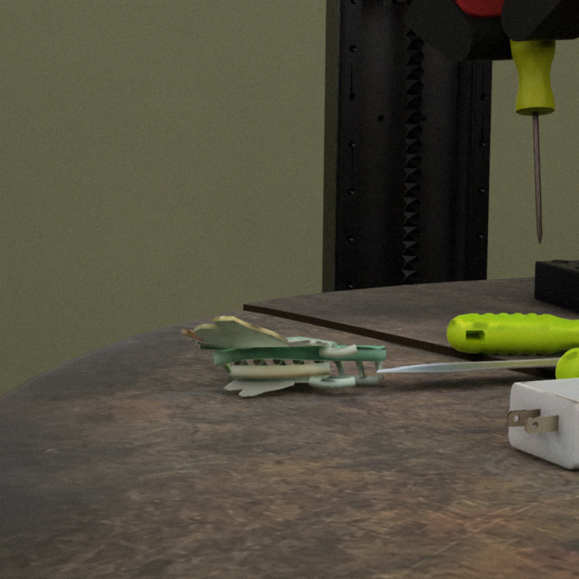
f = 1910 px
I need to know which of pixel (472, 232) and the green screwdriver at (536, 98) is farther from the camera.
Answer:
Pixel (472, 232) is more distant.
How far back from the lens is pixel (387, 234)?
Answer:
It's 65.7 inches away.
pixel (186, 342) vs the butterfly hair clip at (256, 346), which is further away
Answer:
Pixel (186, 342) lies farther out.
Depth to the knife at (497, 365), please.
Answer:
35.7 inches or so.
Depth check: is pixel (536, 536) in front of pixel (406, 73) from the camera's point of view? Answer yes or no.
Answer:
Yes.
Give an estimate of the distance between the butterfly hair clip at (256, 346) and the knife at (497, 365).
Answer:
It comes to 4.6 inches.
